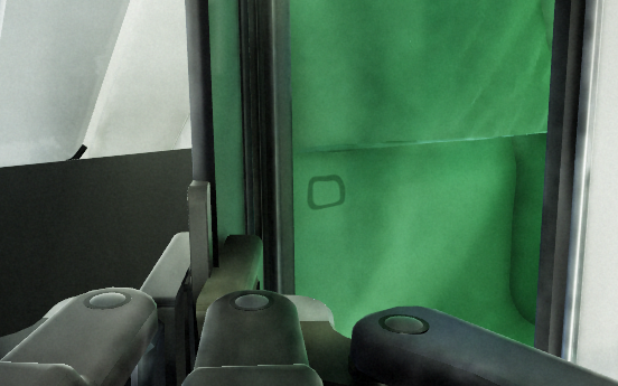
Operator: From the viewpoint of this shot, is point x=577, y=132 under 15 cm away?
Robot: Yes
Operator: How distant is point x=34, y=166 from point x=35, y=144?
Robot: 22.8 cm
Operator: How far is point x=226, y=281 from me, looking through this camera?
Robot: 8.5 cm
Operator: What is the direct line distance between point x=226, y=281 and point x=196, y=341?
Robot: 1.2 cm
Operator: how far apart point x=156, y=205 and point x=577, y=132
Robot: 27.8 cm
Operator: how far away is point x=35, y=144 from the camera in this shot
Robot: 53.3 cm
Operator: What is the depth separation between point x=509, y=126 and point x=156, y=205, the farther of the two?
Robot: 6.9 cm
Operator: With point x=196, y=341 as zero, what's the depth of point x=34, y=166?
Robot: 24.5 cm
